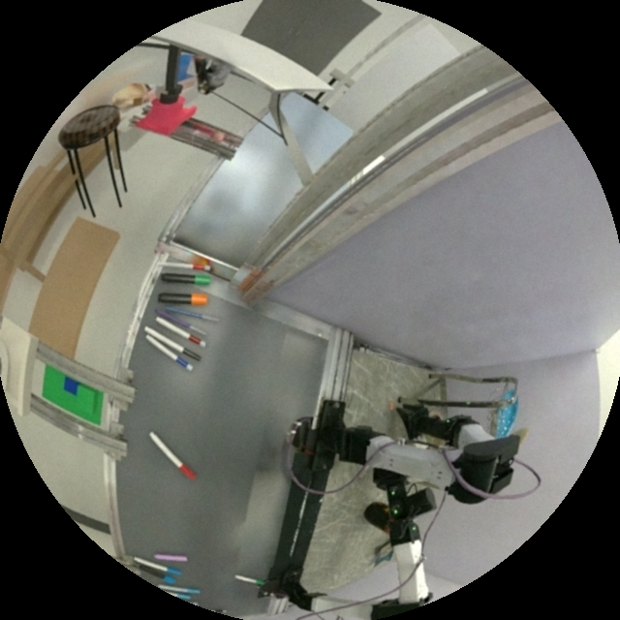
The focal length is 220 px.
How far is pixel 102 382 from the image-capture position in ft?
0.840

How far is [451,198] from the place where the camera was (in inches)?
6.03

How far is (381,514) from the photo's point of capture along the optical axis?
1.537 feet

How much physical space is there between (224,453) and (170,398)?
0.539 feet

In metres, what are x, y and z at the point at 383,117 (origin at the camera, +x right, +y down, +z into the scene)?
(0.067, -0.176, 0.137)

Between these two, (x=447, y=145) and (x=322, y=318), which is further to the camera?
(x=322, y=318)

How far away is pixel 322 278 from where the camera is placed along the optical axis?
0.358 metres

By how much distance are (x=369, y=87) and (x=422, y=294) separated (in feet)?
4.173

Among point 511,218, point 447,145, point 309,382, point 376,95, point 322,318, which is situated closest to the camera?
point 447,145

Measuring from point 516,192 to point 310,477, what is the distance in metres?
0.672

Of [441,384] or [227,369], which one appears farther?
[441,384]

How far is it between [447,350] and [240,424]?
660 mm

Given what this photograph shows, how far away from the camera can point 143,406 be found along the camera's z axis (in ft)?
1.016

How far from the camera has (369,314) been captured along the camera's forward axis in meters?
0.472

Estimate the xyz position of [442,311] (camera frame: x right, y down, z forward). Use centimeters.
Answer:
(26.2, 0.3, 37.9)

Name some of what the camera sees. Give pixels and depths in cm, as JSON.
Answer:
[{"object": "metal dish rack", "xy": [495, 379], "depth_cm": 55.5}]

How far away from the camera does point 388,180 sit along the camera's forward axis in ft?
0.460

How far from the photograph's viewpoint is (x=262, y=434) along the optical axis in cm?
42.7
